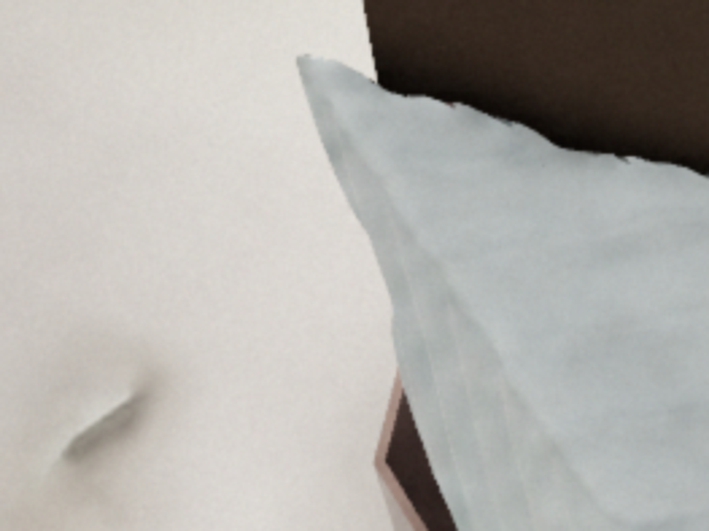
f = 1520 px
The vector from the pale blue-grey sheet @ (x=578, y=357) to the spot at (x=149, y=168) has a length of 58.5 cm.
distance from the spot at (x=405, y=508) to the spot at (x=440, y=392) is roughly 10.9 cm
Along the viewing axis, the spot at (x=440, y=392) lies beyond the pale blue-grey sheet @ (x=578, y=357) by 5.2 cm.
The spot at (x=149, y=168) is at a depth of 81.1 cm.
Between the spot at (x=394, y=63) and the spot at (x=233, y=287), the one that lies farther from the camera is the spot at (x=233, y=287).
